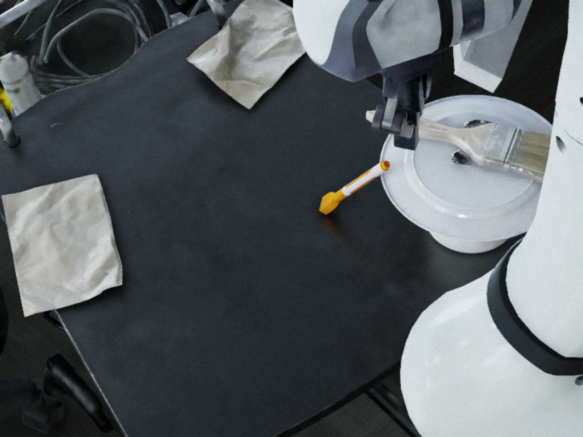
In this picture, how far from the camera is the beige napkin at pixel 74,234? approximately 155 cm
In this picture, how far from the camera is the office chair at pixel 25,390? approximately 213 cm
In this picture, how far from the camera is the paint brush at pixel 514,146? approximately 146 cm
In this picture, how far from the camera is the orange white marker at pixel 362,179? approximately 149 cm
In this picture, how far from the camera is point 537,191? approximately 145 cm
